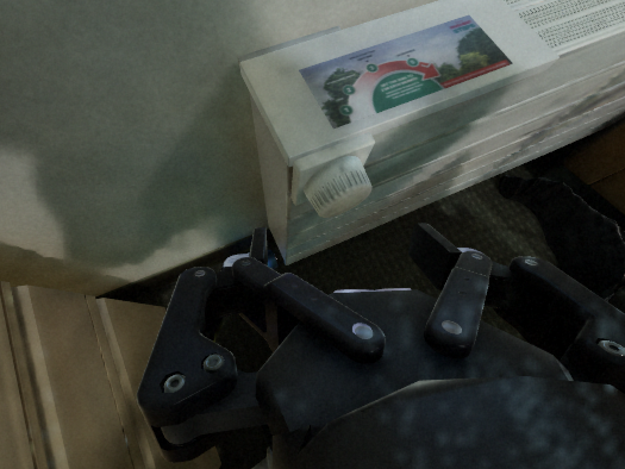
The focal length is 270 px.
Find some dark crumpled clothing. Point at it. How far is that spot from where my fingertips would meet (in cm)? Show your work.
Where the fingertips would meet: pixel (336, 229), depth ≈ 17.0 cm
Dark crumpled clothing: pixel (606, 261), depth ≈ 76.0 cm
Ahead = object depth − fingertip depth = 76.0 − 17.0 = 59.0 cm
Right of the fingertips ≈ 88.2 cm
Down from the fingertips ≈ 5.8 cm
Straight-line distance = √(ahead² + right² + down²) = √(59.0² + 88.2² + 5.8²) = 106.3 cm
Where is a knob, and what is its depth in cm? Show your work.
Pixel: (338, 185)
Opposite edges: (309, 201), (366, 172)
Size in the image = √((366 − 309)² + (201 − 172)²) = 64 px
Actual size ≈ 6.0 cm
Distance = focal length × actual size / size in the image = 270 × 6.0 / 64 = 25.3 cm
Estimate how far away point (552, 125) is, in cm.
51.6
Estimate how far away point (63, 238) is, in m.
0.415
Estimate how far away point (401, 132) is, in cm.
27.9
